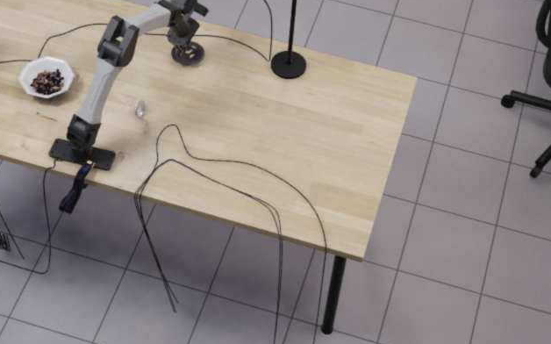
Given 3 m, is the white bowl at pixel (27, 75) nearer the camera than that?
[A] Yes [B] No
[B]
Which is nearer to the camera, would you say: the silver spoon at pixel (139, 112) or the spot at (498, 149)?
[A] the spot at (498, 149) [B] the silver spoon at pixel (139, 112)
[B]
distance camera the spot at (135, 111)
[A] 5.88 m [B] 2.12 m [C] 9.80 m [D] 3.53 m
[D]
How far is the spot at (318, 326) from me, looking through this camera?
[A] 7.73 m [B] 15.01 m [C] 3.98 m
[C]
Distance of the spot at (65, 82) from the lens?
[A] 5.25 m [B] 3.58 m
[B]
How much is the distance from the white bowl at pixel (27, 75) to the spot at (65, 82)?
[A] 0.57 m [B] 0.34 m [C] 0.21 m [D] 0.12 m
[D]
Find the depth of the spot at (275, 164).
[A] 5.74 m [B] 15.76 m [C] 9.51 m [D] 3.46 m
[D]
